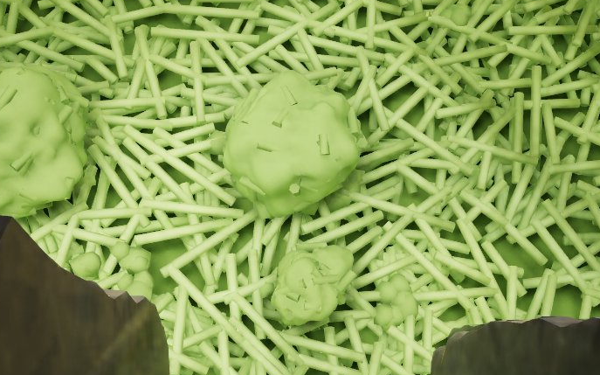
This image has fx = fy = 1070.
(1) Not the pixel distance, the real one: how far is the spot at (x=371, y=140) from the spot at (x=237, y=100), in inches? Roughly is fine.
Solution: 1
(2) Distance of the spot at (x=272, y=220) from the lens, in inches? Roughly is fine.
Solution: 7
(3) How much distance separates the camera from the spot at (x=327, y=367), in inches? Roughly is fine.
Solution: 7
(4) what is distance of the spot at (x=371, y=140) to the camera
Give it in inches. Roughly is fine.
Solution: 7
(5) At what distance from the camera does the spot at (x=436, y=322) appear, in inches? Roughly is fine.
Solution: 7
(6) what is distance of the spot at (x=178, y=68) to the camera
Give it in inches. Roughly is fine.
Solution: 7
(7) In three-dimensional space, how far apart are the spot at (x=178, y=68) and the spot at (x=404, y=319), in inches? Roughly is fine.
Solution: 2
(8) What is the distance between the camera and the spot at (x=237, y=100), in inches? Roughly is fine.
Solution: 7
